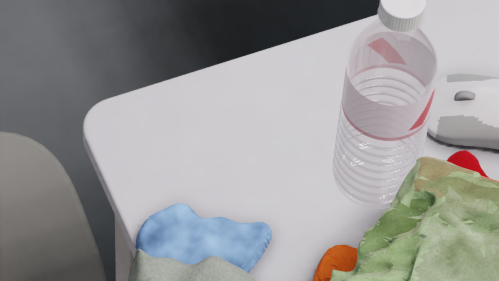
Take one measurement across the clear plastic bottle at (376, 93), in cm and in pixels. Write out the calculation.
Actual size: about 6.3 cm
Edges: (343, 88), (432, 102)
Apparent size = sqrt((432 - 343)^2 + (102 - 88)^2) = 90 px
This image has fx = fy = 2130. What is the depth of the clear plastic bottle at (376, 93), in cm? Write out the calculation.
Distance = focal length * actual size / apparent size = 2130 * 6.3 / 90 = 149.1 cm
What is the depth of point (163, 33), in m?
2.609
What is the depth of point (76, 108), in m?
2.535
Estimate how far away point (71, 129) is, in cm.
251.7
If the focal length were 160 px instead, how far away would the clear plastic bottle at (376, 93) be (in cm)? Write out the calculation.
Distance = focal length * actual size / apparent size = 160 * 6.3 / 90 = 11.2 cm
